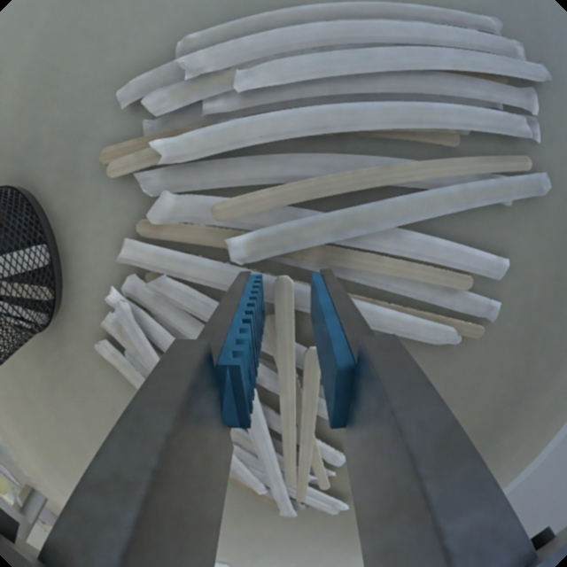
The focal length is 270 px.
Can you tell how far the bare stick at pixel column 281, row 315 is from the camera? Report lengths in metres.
0.096 metres

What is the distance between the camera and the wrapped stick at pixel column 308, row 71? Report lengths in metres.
0.068 metres

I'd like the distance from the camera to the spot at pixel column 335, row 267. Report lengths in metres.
0.098 metres

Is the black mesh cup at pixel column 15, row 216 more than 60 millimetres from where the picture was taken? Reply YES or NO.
YES

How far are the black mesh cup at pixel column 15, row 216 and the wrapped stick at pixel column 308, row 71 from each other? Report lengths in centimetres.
15.2 centimetres

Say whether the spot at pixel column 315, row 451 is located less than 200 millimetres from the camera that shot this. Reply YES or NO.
YES

